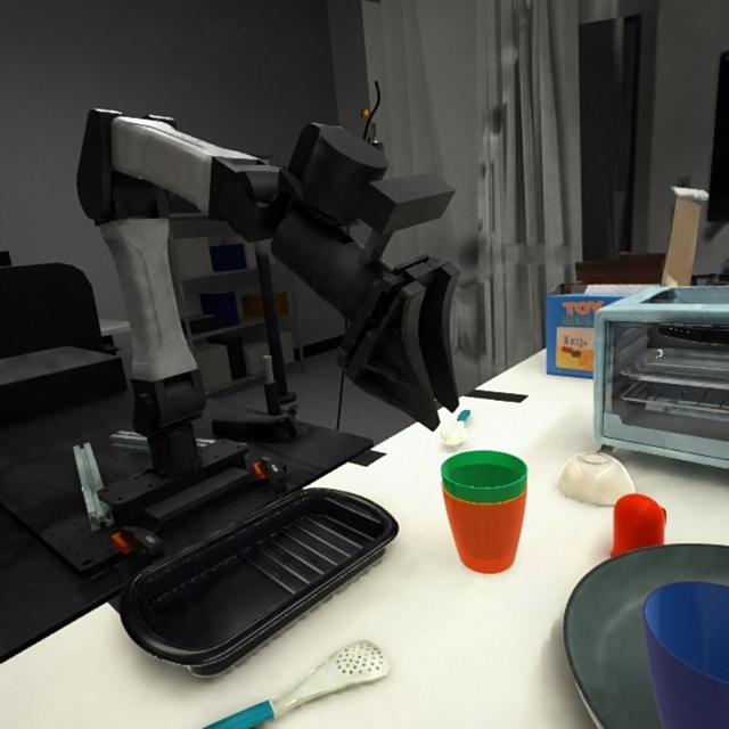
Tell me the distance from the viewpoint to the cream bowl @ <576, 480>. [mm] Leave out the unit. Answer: 566
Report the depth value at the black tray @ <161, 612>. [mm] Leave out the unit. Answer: 449
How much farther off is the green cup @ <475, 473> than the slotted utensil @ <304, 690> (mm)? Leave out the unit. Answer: 145
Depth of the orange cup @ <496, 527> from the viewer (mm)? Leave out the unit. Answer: 433
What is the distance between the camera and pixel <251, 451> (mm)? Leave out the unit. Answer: 827
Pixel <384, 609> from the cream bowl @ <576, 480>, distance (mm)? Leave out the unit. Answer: 273
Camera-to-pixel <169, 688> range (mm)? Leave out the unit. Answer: 371
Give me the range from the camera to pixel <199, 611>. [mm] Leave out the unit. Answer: 445
